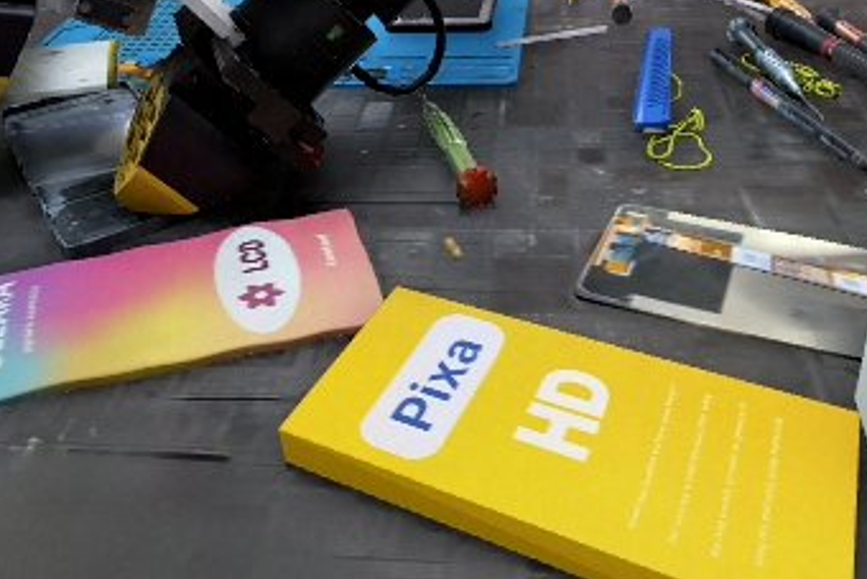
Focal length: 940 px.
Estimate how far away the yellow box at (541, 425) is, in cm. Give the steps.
Real size ≈ 17.7 cm
Edges: (347, 349), (854, 547)
Size in pixels = sqrt((854 - 347)^2 + (547 - 349)^2) = 544 px
Distance = focal length * real size / size in pixels = 940 * 17.7 / 544 = 30.6 cm
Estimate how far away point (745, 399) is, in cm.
31.5
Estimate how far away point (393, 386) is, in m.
0.328
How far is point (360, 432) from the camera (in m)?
0.311
